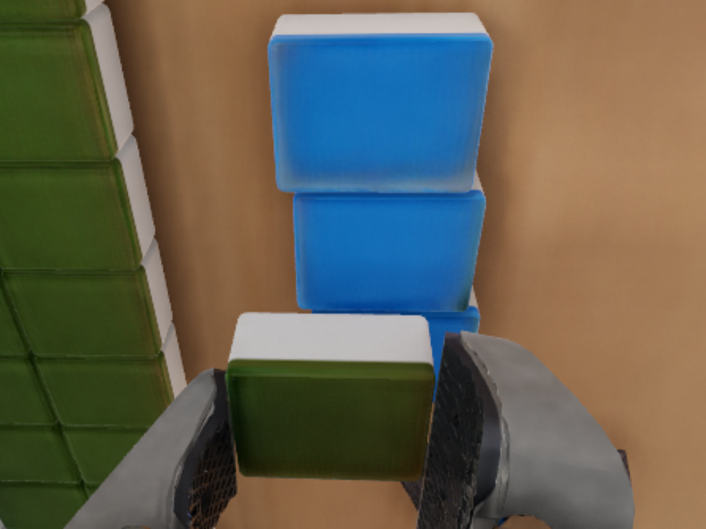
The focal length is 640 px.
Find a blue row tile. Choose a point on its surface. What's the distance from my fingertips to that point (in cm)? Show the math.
Where the fingertips would meet: pixel (332, 382), depth ≈ 13.1 cm
Blue row tile: pixel (334, 95), depth ≈ 12.6 cm
Forward = object depth − fingertip depth = 12.6 − 13.1 = -0.5 cm
Right of the fingertips ≈ 0.0 cm
Down from the fingertips ≈ -5.7 cm
Distance = √(forward² + right² + down²) = √((-0.5)² + 0.0² + (-5.7)²) = 5.7 cm
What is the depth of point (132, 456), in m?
0.103
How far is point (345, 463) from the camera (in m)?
0.122
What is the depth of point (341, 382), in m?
0.109
